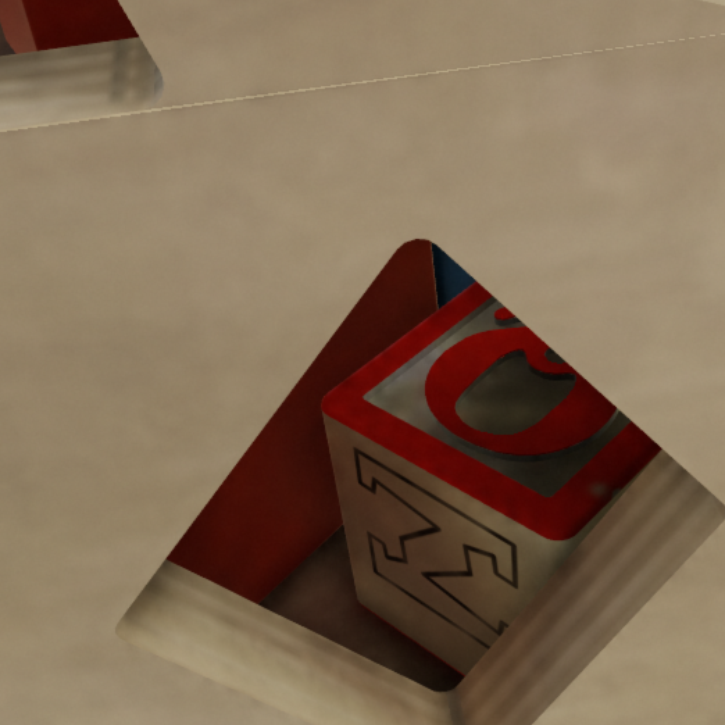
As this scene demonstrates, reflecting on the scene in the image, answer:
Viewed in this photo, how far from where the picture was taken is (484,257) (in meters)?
0.07

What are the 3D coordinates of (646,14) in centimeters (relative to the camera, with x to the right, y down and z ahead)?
(1.4, -1.7, 5.8)

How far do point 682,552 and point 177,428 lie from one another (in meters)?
0.04

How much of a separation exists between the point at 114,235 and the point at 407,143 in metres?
0.02

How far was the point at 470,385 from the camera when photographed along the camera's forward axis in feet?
0.37

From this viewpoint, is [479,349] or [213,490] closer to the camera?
[213,490]

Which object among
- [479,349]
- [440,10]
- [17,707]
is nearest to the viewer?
[440,10]

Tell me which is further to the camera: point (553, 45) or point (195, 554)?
point (195, 554)

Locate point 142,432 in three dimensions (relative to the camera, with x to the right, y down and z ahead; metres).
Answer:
(-0.013, 0.004, 0.071)

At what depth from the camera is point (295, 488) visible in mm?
130

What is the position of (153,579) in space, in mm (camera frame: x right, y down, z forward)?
(-16, 16, 89)

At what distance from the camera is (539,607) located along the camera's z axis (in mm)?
98

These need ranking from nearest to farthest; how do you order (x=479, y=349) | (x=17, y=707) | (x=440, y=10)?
(x=440, y=10), (x=17, y=707), (x=479, y=349)

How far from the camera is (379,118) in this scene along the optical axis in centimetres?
6.0

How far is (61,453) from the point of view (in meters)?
0.07

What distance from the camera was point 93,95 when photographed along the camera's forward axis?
0.06m

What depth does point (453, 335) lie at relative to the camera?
120 mm

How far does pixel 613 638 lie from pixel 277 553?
5.2cm

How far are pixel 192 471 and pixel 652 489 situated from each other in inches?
1.45

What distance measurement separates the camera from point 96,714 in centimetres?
8.7

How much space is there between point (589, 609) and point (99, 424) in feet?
0.14

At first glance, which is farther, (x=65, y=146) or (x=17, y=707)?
(x=17, y=707)
